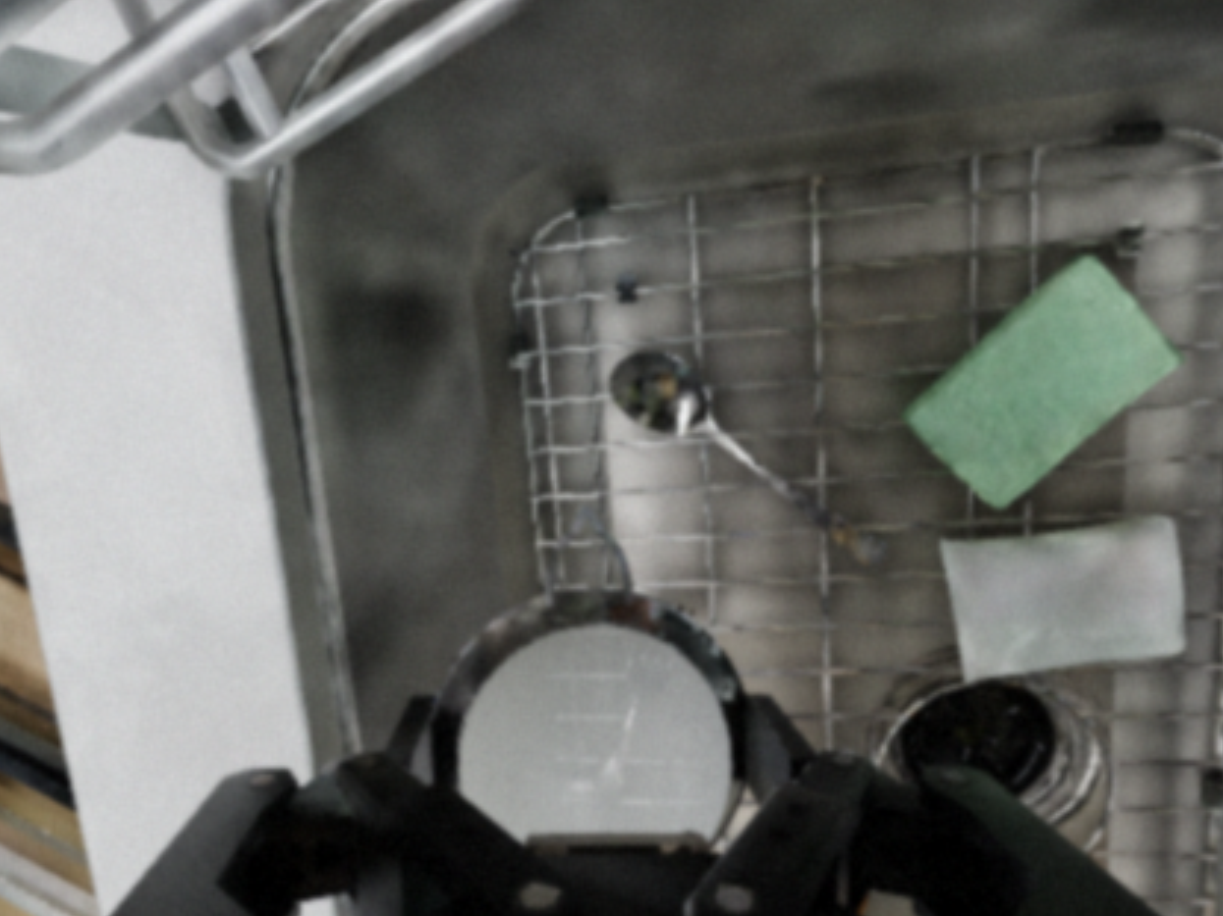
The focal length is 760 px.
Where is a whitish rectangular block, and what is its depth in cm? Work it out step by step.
Pixel: (997, 614)
Opposite edges: (1057, 533), (1075, 665)
Span in the image = sqrt((1075 - 1057)^2 + (665 - 533)^2) = 133 px
True span: about 6.6 cm
Distance from the camera = focal length * true span / span in the image = 760 * 6.6 / 133 = 37.7 cm
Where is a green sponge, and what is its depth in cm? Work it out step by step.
Pixel: (1088, 331)
Opposite edges: (991, 330), (1087, 436)
Span in the image = sqrt((1087 - 991)^2 + (436 - 330)^2) = 143 px
True span: about 6.9 cm
Distance from the camera = focal length * true span / span in the image = 760 * 6.9 / 143 = 36.7 cm
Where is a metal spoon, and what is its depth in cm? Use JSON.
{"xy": [652, 384], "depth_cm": 40.1}
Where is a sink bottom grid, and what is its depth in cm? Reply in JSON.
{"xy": [1124, 237], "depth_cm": 35.4}
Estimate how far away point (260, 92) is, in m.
0.172
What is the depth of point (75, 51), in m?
0.206
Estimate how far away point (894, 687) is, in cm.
44.6
